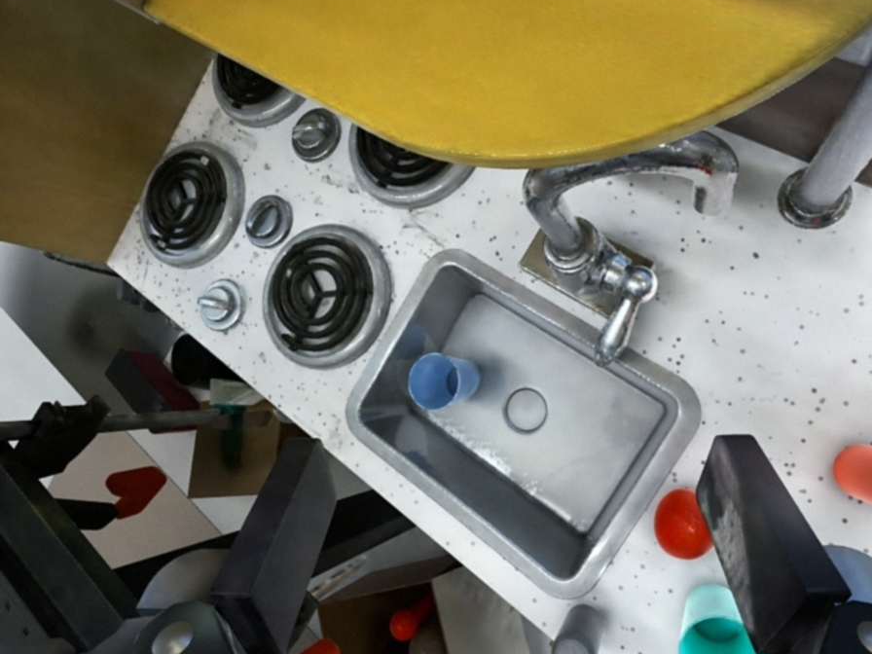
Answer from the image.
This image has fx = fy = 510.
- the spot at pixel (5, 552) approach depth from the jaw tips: 12.3 centimeters
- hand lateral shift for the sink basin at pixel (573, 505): 6.1 centimeters to the right
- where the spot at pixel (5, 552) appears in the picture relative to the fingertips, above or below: below
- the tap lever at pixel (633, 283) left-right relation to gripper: right
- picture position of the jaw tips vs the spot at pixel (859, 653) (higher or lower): higher
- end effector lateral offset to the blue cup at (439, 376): 5.9 centimeters to the left
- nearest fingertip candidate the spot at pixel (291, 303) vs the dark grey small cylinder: the dark grey small cylinder
